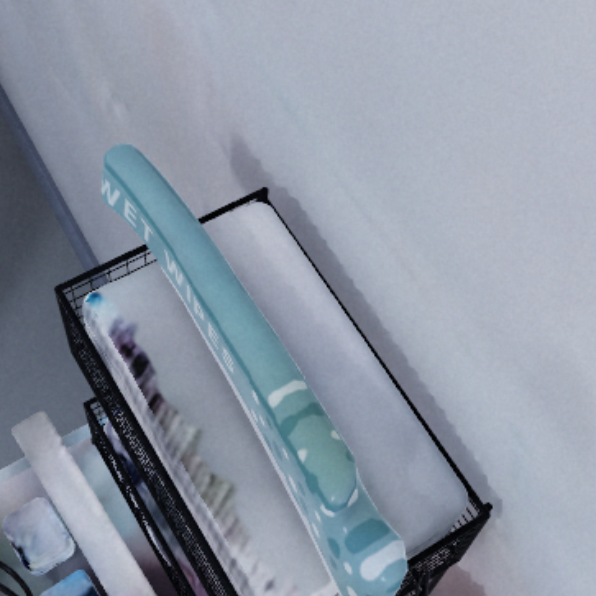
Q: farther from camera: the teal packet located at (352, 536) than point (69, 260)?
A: No
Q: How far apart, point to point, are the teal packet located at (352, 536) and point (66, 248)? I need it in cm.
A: Roughly 135.0 centimeters
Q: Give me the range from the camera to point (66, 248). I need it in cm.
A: Roughly 184.1 centimeters
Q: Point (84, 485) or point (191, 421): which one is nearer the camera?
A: Point (191, 421)
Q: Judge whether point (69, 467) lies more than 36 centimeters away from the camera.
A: Yes
